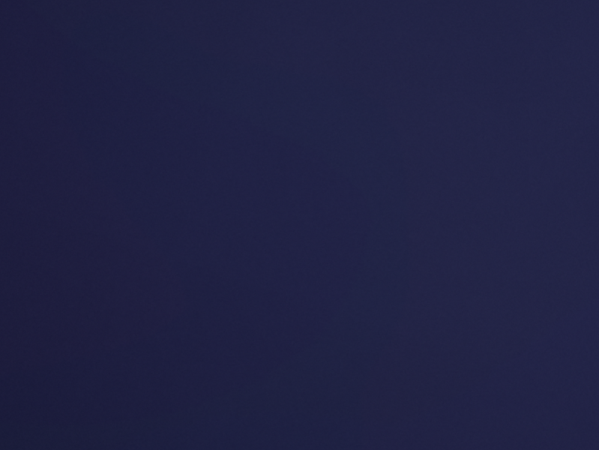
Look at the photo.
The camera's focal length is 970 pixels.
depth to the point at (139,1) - 30.3 cm
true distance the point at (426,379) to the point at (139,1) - 15.1 cm
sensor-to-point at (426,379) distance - 31.8 cm
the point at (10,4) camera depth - 31.0 cm
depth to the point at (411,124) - 30.0 cm
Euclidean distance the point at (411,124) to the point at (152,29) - 8.6 cm
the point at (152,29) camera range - 30.5 cm
